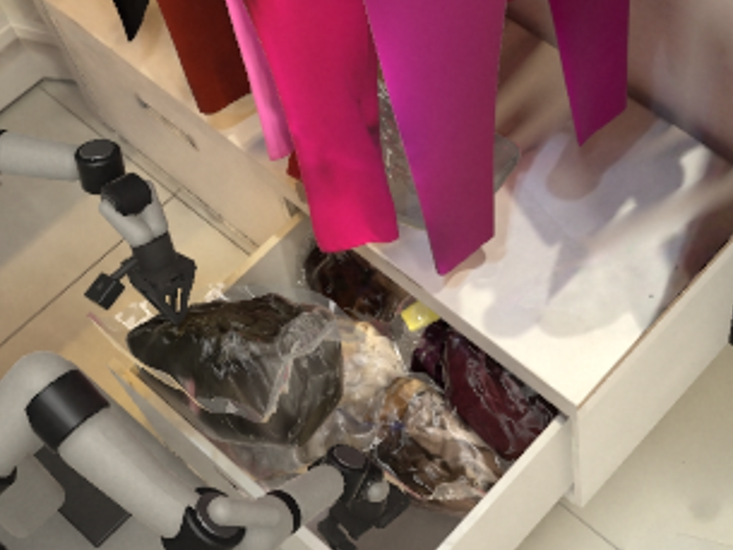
Of the spot at [243, 200] and the spot at [498, 534], the one sitting further away is the spot at [243, 200].
The spot at [352, 476] sits 1.97 m from the camera.
In this image, the depth of the drawer at [265, 207] is roughly 2.47 m.
The estimated depth of the spot at [56, 25] from the camera is 2.62 m.
